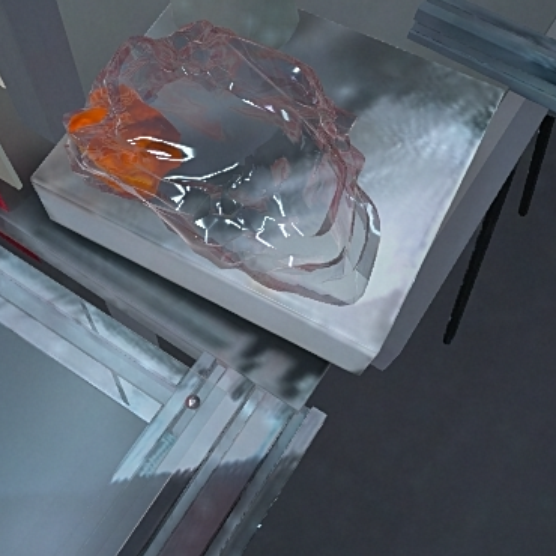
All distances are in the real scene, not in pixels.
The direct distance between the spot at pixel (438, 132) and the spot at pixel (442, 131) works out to 3 millimeters.
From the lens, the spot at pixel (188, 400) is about 321 millimeters away.
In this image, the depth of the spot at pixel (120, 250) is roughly 359 millimeters.
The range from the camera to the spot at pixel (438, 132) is 381 millimeters.
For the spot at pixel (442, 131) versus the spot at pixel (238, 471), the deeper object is the spot at pixel (442, 131).
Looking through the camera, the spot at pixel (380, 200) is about 352 millimeters away.
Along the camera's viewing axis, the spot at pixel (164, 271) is 353 millimeters out.
